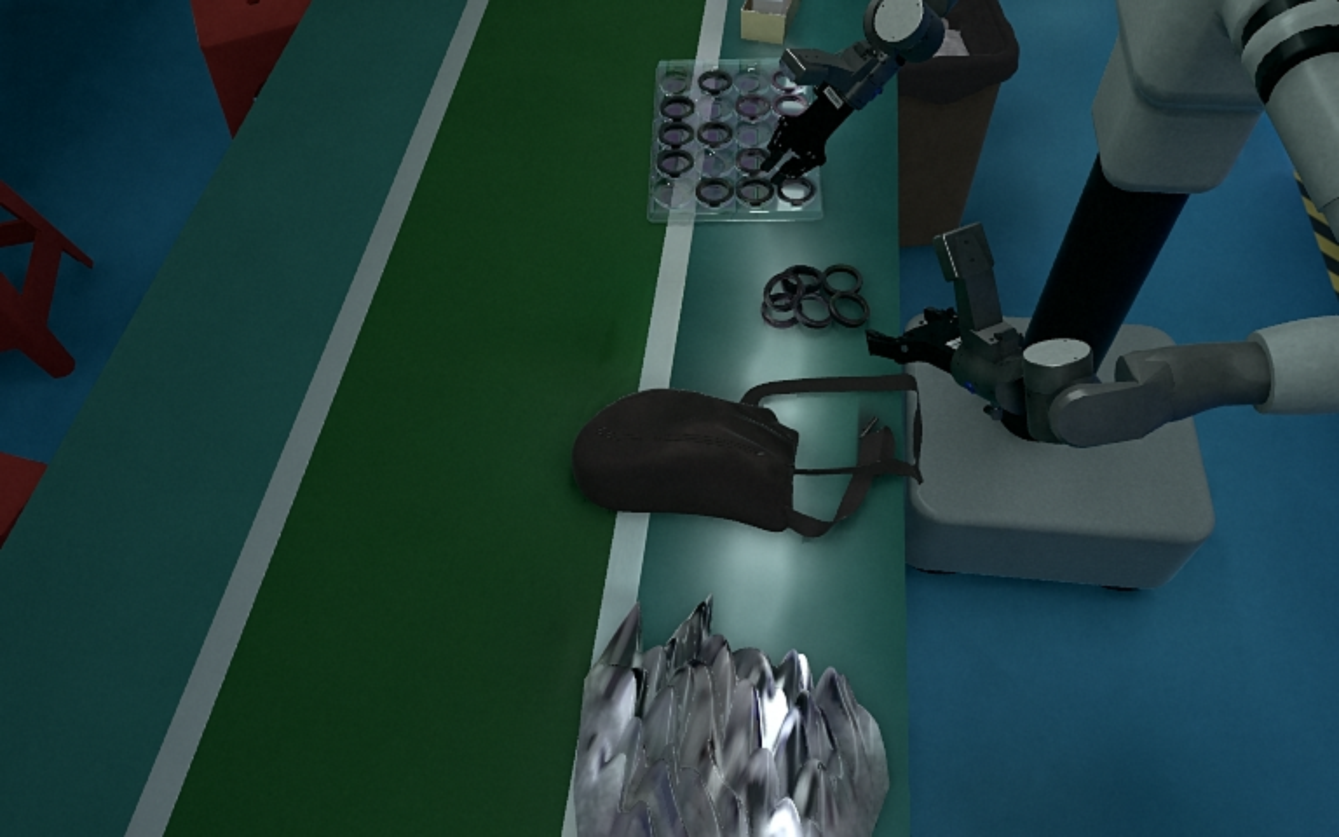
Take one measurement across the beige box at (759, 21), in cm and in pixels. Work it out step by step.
True size ~ 9.3 cm
Edge pixels: (741, 21), (793, 21)
Size in the image = 793 - 741 = 52 px
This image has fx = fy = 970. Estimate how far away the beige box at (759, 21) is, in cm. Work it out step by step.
Depth = focal length * true size / size in the image = 970 * 9.3 / 52 = 173.5 cm
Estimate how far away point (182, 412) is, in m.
1.274
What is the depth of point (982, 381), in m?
0.951
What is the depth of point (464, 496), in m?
1.182
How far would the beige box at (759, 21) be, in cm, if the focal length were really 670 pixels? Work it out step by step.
Depth = focal length * true size / size in the image = 670 * 9.3 / 52 = 119.8 cm
